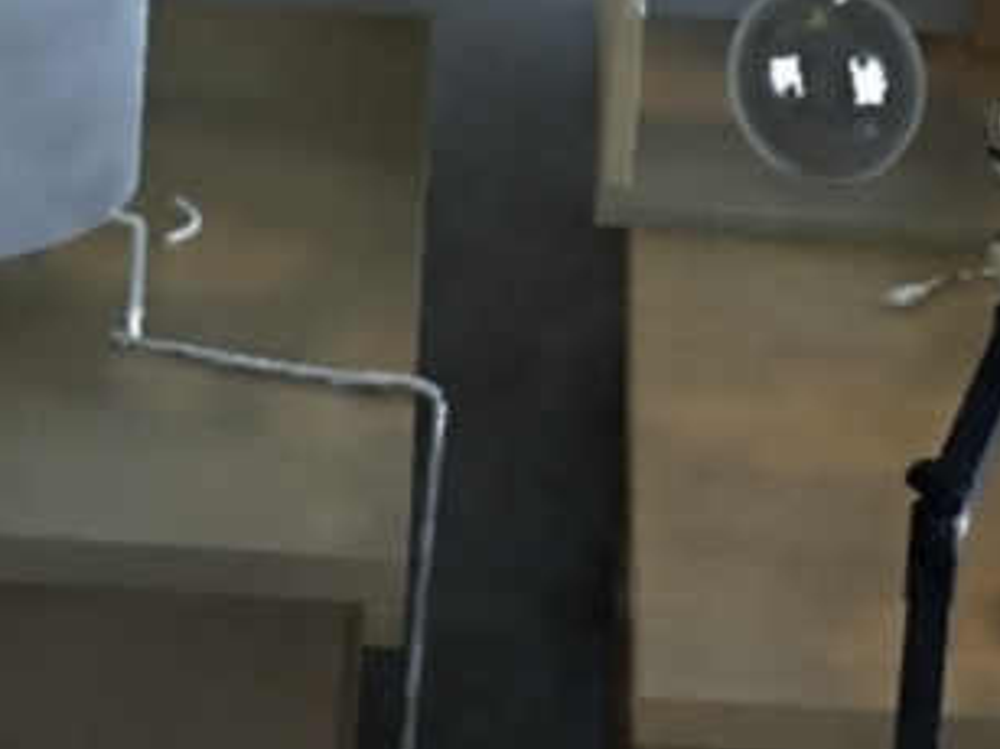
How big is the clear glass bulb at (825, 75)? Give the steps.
Physical span ≈ 11.7 cm
Edge pixels: (754, 3), (901, 151)
Span in the image = √((901 - 754)² + (151 - 3)²) = 209 px
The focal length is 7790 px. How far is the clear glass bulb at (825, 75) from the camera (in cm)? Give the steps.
Depth = focal length × physical span / span in the image = 7790 × 11.7 / 209 = 436.1 cm
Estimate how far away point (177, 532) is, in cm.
395.2
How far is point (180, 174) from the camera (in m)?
4.357
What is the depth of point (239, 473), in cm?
401.8
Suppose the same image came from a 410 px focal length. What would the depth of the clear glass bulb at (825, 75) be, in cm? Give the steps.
Depth = focal length × physical span / span in the image = 410 × 11.7 / 209 = 23.0 cm
